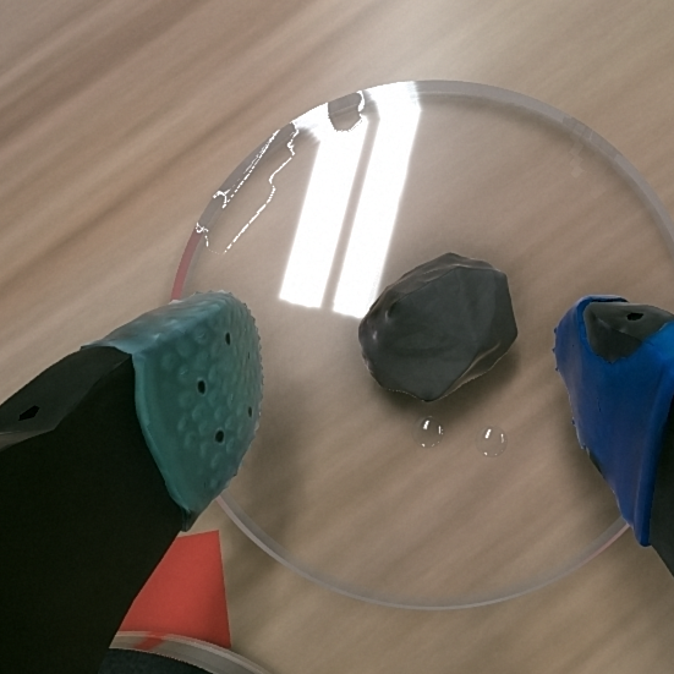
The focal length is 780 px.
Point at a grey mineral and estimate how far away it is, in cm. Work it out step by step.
Location: (474, 327)
Edges: (367, 369), (508, 285)
Apparent size = √((508 - 367)² + (369 - 285)²) = 164 px
Actual size ≈ 2.7 cm
Depth = focal length × actual size / apparent size = 780 × 2.7 / 164 = 12.8 cm
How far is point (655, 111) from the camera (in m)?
0.145
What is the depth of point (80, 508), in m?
0.086
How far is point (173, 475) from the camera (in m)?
0.100
